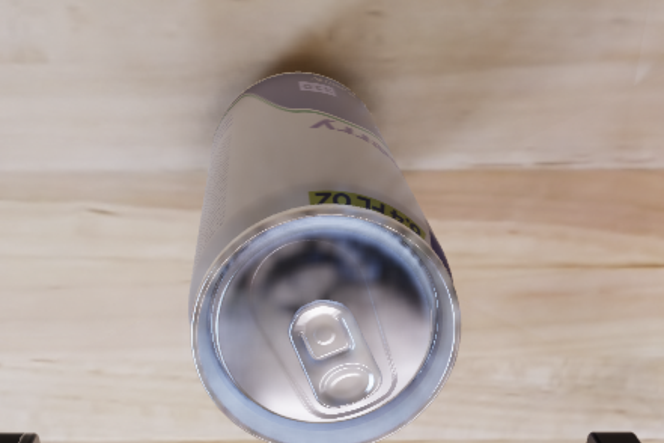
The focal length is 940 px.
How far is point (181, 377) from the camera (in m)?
0.332
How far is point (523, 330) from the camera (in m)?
0.324
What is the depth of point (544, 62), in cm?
28.4
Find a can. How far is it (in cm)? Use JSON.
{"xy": [354, 363], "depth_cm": 17.9}
